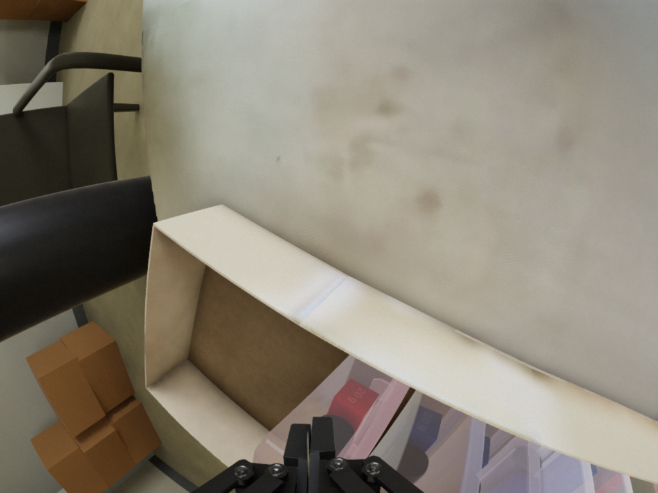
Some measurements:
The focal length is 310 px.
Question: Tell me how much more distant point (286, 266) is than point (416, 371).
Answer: The extra depth of point (286, 266) over point (416, 371) is 47 mm.

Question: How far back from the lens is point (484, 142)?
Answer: From the lens, point (484, 142) is about 137 mm away.

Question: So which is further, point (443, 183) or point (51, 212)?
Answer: Depth comparison of point (443, 183) and point (51, 212): the farther is point (51, 212).

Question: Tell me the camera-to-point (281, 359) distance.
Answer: From the viewpoint of this photo, point (281, 359) is 233 mm away.

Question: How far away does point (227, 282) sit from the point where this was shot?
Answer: Along the camera's viewing axis, point (227, 282) is 234 mm out.

